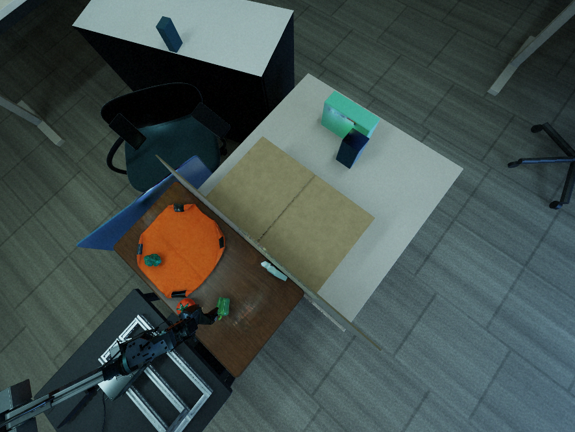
Weighing the upright cardboard panel at <298, 279> against the spot at pixel <160, 261> for camera distance, the nearer is the upright cardboard panel at <298, 279>.
Of the spot at pixel <386, 158> and the orange cloth at <184, 238>, the camera is farther from the spot at pixel <386, 158>.
The spot at pixel <197, 65> appears at a camera distance of 108.2 cm.
The spot at pixel <85, 301> and the spot at pixel <281, 35> differ in depth, and the closer of them is the spot at pixel <281, 35>.
The spot at pixel <413, 292> sits 140.9 cm from the camera.
The distance between the lens and the spot at pixel <191, 405> is 70.5 cm.
